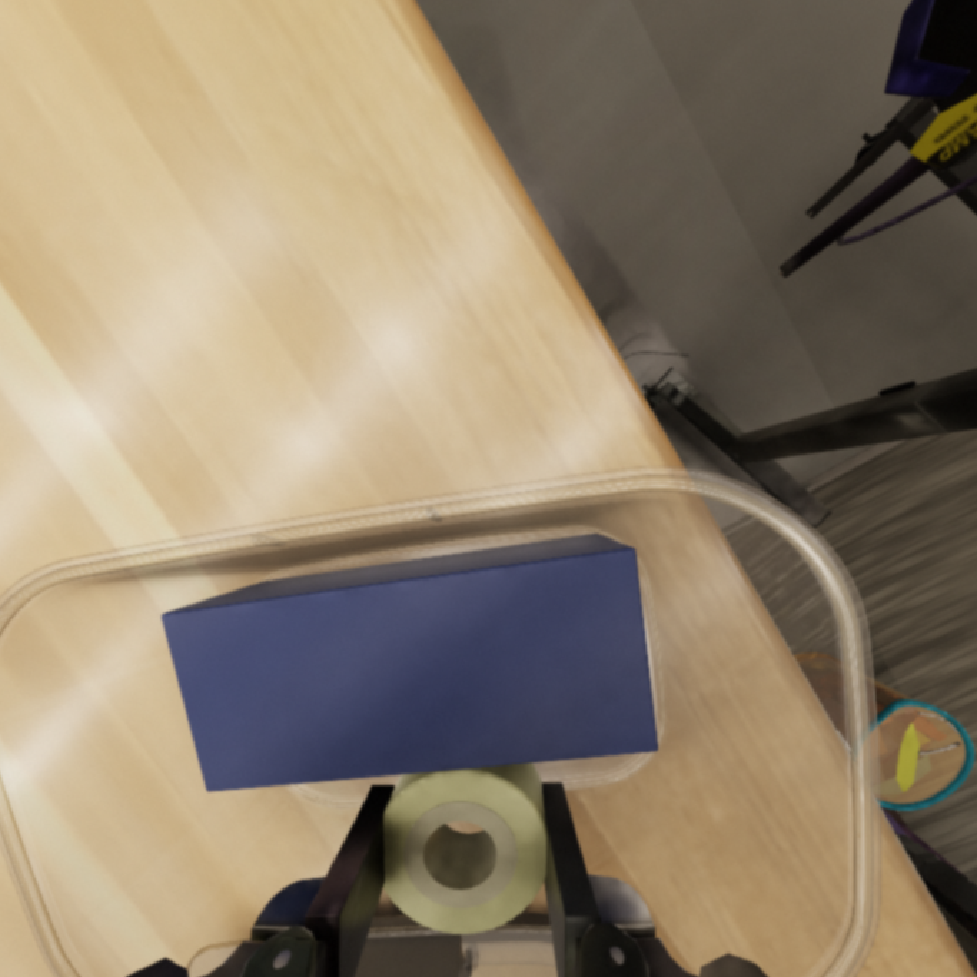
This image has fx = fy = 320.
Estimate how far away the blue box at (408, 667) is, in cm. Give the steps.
Physical size ≈ 12.7 cm
Edge pixels: (180, 693), (646, 640)
Size in pixels = sqrt((646 - 180)^2 + (693 - 640)^2) = 469 px
Distance from the camera = focal length * physical size / size in pixels = 320 * 12.7 / 469 = 8.7 cm
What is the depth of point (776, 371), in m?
0.98
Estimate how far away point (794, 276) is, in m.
0.94
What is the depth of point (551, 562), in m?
0.08
